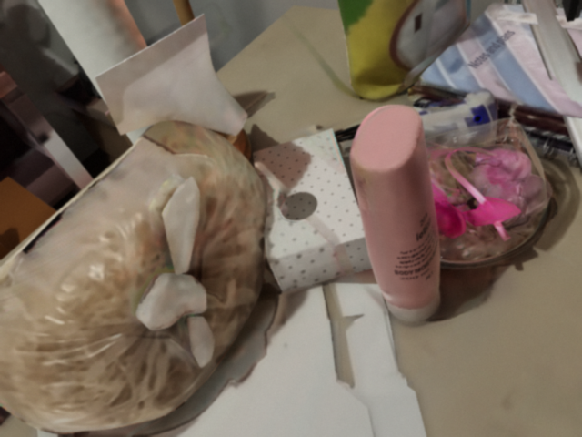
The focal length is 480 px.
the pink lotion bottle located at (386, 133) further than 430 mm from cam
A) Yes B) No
B
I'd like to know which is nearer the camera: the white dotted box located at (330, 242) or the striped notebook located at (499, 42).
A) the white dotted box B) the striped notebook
A
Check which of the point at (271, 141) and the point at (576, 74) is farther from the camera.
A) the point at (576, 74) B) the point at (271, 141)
B
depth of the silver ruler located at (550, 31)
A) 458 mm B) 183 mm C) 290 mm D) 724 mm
A
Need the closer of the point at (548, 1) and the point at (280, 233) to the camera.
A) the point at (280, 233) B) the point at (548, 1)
A
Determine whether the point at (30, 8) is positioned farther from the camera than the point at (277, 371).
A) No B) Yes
B
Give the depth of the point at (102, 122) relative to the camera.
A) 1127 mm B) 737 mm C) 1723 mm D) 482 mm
C
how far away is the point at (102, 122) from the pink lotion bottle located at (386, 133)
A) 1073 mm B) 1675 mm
B
